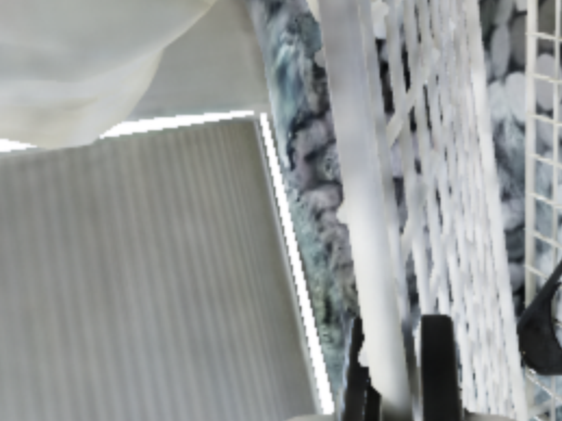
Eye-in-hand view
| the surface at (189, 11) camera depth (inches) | 3.0 |
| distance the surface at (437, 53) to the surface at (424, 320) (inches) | 4.6 |
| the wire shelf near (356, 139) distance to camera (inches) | 4.9 |
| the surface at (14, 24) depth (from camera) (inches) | 2.6 |
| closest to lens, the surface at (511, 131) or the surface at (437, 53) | surface at (437, 53) |
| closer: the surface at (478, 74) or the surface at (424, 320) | surface at (424, 320) |
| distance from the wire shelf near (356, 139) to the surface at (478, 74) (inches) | 9.8 |
